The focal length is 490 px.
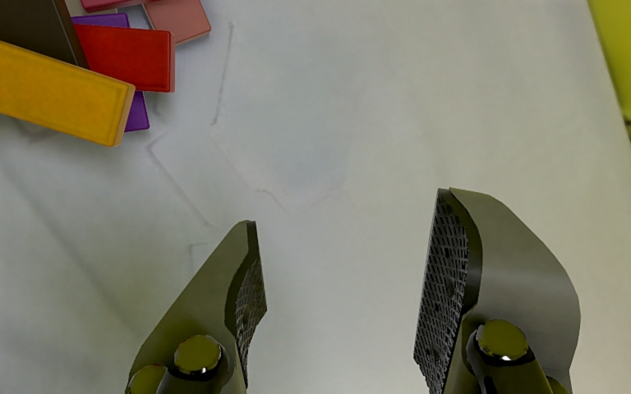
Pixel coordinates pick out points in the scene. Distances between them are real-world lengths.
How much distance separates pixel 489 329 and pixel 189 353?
5.1 centimetres

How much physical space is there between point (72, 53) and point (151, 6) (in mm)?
61

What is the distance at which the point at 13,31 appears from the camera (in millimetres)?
216

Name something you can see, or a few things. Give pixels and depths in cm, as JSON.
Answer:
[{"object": "yellow-orange block", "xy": [64, 102], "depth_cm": 21.2}]

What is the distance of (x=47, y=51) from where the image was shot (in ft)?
0.716

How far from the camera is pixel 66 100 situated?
0.212m

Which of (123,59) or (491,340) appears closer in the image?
(491,340)

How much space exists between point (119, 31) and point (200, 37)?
5.8 cm

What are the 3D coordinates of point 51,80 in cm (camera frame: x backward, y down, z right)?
(-21.0, -5.0, -11.3)

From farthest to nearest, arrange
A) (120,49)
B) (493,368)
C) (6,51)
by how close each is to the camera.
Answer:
(120,49) > (6,51) > (493,368)

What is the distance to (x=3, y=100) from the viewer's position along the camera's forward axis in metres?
0.210

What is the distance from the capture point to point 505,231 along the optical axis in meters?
0.091

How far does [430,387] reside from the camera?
12.7cm

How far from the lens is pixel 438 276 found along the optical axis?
0.361 feet

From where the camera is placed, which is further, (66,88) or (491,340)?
(66,88)

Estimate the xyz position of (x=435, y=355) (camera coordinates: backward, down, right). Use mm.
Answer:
(-121, 39, 30)

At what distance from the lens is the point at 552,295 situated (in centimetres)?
8.4

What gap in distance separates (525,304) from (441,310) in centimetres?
2.9
